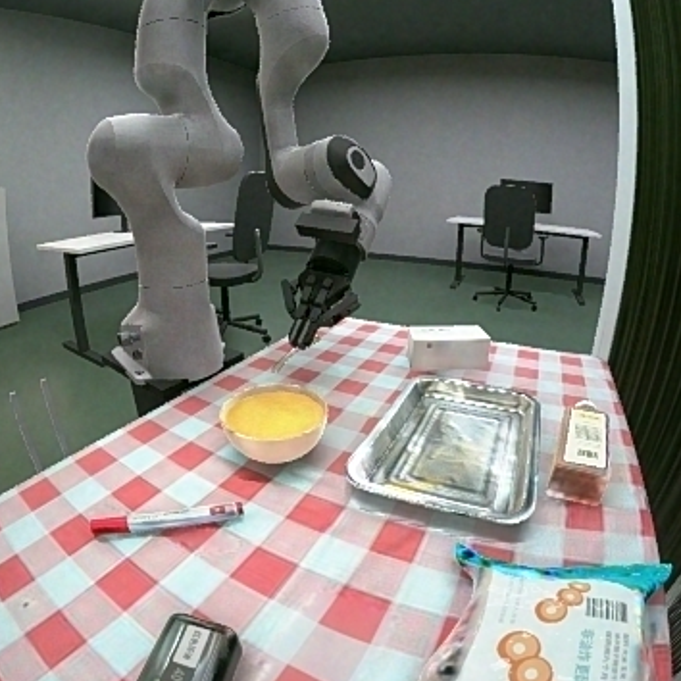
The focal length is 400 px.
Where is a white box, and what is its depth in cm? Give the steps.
Location: (464, 349)
Edges: (447, 327), (448, 369)
Size in pixels = √((448 - 447)² + (369 - 327)²) = 42 px
Physical size ≈ 7.0 cm
Distance = focal length · physical size / size in pixels = 400 · 7.0 / 42 = 66.7 cm
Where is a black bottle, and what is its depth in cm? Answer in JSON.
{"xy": [206, 651], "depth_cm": 15.5}
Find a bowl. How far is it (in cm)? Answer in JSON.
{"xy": [277, 429], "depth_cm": 38.9}
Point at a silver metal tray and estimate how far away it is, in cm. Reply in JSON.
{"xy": [472, 472], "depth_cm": 38.4}
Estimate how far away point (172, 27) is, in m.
0.428
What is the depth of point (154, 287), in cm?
51.3
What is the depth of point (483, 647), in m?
0.164
